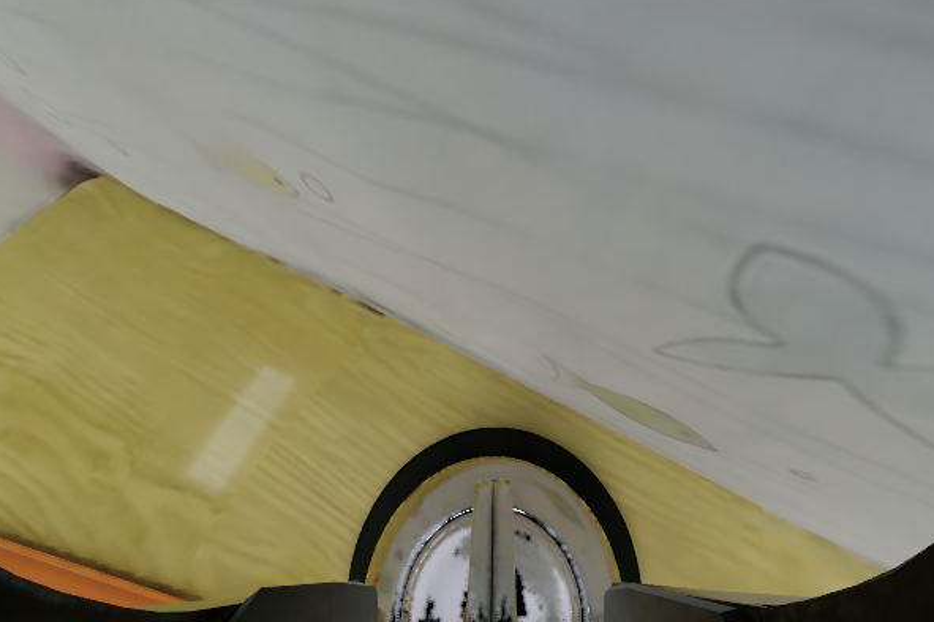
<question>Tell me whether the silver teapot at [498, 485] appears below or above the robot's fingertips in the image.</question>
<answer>Above</answer>
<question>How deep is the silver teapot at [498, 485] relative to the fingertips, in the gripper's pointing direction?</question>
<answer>Around 2.3 inches</answer>
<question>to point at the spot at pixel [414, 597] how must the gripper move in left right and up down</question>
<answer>Left 1.3 inches; down 2.7 inches</answer>
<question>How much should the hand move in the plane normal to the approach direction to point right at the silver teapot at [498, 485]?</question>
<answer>Right 0.1 inches; down 0.5 inches</answer>
